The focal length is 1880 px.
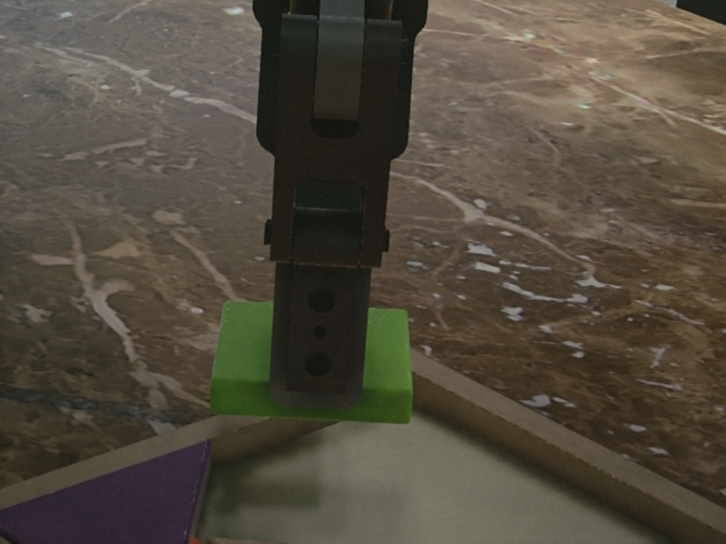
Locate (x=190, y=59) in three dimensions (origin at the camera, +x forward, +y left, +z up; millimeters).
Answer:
(823, 76, 93)

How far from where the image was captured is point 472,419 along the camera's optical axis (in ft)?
1.662

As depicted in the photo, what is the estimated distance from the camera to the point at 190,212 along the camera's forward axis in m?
0.654

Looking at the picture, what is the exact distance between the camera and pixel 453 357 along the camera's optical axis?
22.02 inches

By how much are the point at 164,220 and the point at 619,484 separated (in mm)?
230

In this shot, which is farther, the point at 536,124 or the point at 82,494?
the point at 536,124

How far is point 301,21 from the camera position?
373 mm

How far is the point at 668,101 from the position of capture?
815 millimetres

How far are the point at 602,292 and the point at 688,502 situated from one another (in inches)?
6.25

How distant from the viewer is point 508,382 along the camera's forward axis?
546 mm

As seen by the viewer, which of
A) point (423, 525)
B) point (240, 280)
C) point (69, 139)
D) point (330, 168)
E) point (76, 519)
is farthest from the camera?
point (69, 139)

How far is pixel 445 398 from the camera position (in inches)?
20.18

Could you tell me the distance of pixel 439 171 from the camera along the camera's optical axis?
2.333ft

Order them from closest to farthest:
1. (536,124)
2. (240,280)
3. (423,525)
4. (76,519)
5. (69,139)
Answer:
(76,519)
(423,525)
(240,280)
(69,139)
(536,124)

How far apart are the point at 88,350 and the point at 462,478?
0.414ft

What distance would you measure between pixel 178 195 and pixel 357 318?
246mm

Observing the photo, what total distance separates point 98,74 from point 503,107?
0.172m

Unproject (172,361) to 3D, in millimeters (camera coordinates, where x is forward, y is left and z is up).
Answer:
(544, 55, -26)

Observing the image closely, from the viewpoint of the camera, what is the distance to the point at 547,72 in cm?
84.4

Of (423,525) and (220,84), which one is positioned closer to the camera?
(423,525)

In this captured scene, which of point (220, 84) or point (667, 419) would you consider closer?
point (667, 419)

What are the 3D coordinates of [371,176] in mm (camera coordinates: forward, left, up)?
(389, -2, 20)

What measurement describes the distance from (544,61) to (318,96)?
49.3 cm
